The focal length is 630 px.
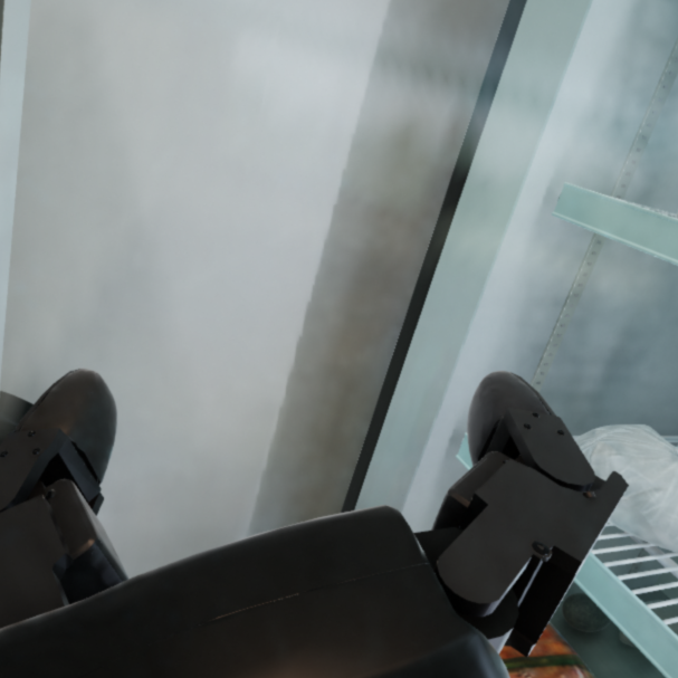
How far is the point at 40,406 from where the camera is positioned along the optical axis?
15.9 cm

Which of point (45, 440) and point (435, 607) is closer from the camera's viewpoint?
point (435, 607)

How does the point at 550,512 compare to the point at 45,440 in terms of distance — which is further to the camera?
the point at 45,440

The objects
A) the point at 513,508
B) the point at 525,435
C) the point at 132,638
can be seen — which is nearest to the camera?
the point at 132,638

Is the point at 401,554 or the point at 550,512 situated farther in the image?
the point at 550,512

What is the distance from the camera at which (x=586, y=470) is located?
0.440 ft

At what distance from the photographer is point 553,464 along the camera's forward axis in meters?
0.133

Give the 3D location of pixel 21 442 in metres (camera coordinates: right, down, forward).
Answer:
(-0.074, 0.024, 0.147)

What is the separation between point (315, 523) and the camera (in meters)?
0.100

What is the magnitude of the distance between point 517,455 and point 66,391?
116 millimetres

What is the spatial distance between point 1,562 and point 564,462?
11.5 centimetres

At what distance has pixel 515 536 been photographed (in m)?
0.110

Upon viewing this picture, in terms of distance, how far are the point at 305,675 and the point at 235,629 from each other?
11 millimetres

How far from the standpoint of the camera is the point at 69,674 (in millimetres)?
78

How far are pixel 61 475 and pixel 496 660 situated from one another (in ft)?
0.364

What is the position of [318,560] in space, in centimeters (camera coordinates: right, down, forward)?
(-0.3, 3.3, 9.2)

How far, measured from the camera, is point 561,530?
0.114m

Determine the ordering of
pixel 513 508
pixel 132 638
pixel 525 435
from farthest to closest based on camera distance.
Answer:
pixel 525 435
pixel 513 508
pixel 132 638

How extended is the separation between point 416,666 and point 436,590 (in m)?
0.012

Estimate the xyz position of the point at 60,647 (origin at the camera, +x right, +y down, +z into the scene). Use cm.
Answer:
(-3.7, 4.1, 8.2)

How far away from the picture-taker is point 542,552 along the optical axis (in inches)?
4.22

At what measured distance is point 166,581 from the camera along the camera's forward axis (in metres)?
0.089
